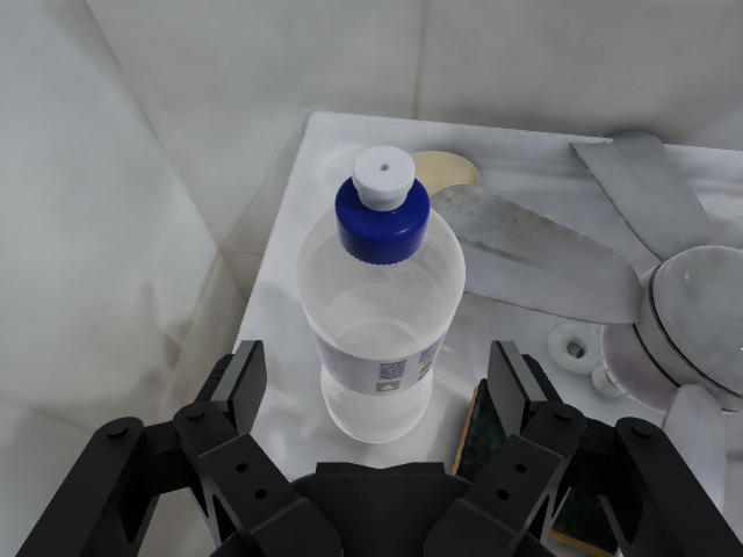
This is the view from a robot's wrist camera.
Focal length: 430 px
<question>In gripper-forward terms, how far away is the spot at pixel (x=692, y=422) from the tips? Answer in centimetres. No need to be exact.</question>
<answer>3</answer>
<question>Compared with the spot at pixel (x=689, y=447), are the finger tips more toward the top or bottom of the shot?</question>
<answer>top</answer>
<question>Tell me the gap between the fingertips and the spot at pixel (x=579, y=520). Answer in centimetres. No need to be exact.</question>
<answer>14</answer>
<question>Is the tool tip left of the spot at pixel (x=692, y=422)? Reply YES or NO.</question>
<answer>YES</answer>
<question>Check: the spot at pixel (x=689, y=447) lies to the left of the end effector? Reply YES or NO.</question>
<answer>NO</answer>
